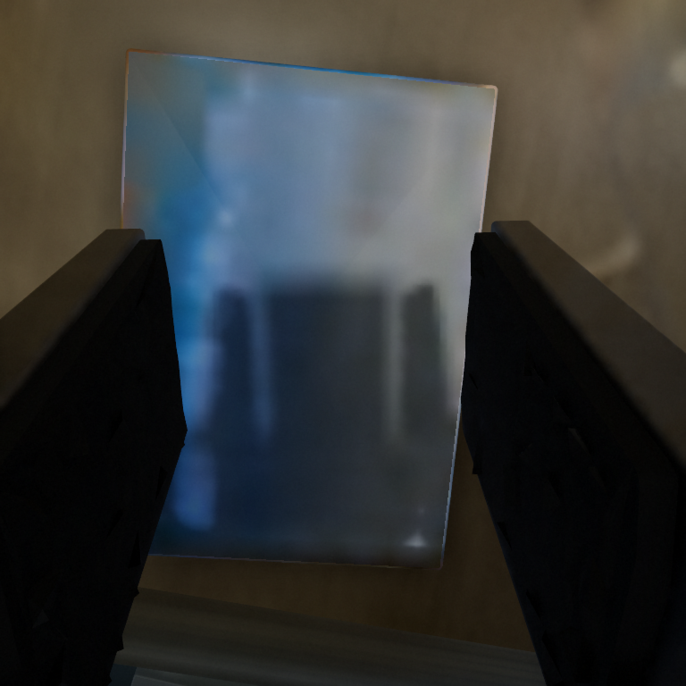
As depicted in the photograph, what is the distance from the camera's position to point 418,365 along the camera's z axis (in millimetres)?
155

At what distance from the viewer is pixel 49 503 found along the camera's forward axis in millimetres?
43

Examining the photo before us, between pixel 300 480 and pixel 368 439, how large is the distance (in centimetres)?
1.7

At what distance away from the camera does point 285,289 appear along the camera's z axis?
151mm

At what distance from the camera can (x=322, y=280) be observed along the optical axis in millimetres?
151

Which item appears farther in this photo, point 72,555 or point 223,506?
point 223,506

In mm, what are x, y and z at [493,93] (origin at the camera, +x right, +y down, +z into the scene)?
(30, -50, 146)

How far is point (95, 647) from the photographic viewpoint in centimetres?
5.0

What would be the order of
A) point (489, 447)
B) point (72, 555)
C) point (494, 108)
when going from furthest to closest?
1. point (494, 108)
2. point (489, 447)
3. point (72, 555)

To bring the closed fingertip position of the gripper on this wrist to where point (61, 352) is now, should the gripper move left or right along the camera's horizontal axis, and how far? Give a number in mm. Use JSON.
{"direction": "left", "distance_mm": 17}

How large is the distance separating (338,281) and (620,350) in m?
0.107

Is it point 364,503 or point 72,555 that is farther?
point 364,503

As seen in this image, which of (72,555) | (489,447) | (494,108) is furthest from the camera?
(494,108)

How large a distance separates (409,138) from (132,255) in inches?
3.58

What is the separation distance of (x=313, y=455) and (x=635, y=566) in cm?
12.3

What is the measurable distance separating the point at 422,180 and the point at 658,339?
10.5 cm

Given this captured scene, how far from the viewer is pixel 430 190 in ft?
0.487

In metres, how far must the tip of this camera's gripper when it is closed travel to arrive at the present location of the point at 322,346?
0.074

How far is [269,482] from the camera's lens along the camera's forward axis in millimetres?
157

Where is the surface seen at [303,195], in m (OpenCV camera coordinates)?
(-0.008, -0.030, 0.147)

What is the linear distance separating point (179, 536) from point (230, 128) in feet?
0.286

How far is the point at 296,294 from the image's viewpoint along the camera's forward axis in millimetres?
151

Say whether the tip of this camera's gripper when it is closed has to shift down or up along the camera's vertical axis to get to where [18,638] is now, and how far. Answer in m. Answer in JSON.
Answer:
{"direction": "down", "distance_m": 0.016}

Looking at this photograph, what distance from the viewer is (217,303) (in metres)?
0.150

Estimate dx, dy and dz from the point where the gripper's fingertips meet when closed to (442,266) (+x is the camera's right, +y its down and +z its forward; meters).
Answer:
(0.023, -0.015, 0.072)

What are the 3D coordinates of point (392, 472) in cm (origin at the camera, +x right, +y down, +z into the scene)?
(1.1, 2.9, 15.9)
